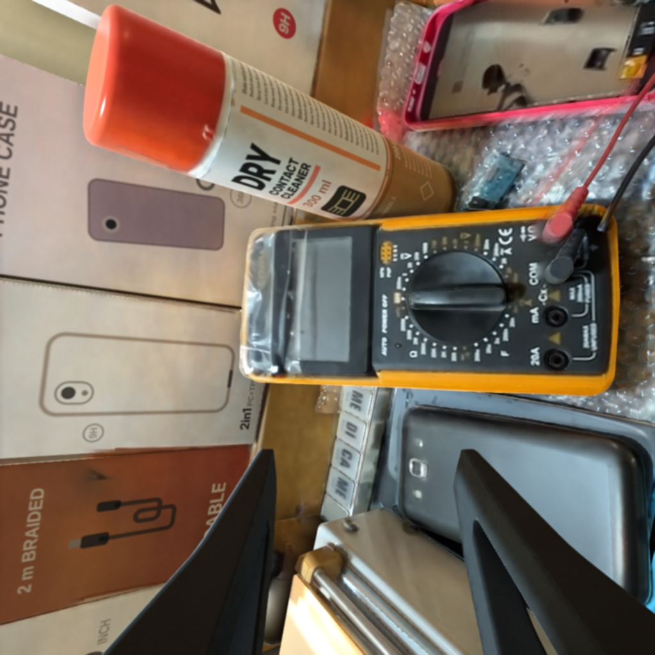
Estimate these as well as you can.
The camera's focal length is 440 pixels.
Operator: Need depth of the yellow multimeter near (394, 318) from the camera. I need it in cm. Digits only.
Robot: 22.1
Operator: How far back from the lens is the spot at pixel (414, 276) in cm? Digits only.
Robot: 21.6
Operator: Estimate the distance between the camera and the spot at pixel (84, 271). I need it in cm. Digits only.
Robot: 23.8
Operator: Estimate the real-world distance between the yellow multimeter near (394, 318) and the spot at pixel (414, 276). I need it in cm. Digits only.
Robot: 2.3
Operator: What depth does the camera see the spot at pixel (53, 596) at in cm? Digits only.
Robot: 25.7
